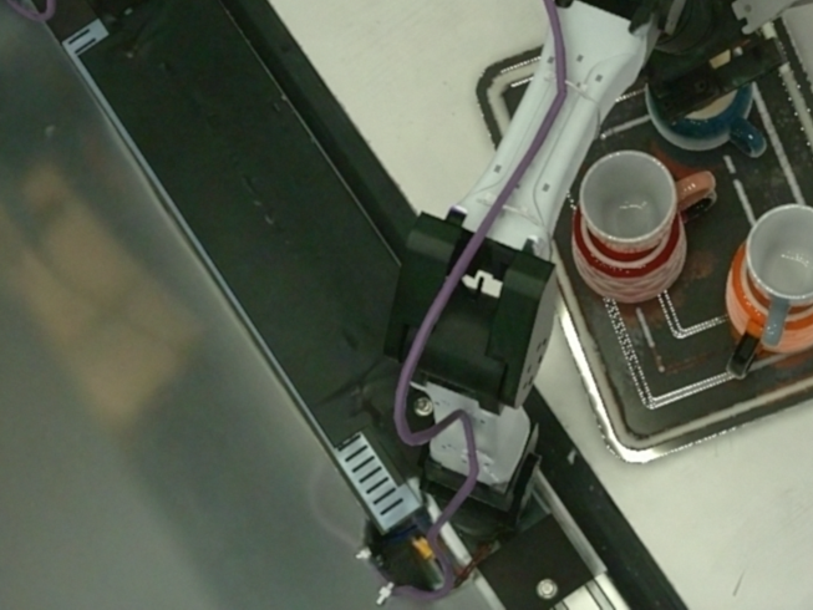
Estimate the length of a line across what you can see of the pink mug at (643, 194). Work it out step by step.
Actual size ≈ 6.9 cm
Opposite edges: (605, 155), (671, 223)
Size in the image = sqrt((671 - 605)^2 + (223 - 155)^2) = 95 px
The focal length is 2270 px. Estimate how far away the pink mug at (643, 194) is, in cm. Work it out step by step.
Depth = focal length * actual size / size in the image = 2270 * 6.9 / 95 = 164.9 cm
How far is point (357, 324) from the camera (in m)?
1.838
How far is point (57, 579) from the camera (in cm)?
180.5
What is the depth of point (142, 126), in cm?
190.1
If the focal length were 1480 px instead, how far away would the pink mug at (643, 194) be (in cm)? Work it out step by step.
Depth = focal length * actual size / size in the image = 1480 * 6.9 / 95 = 107.5 cm
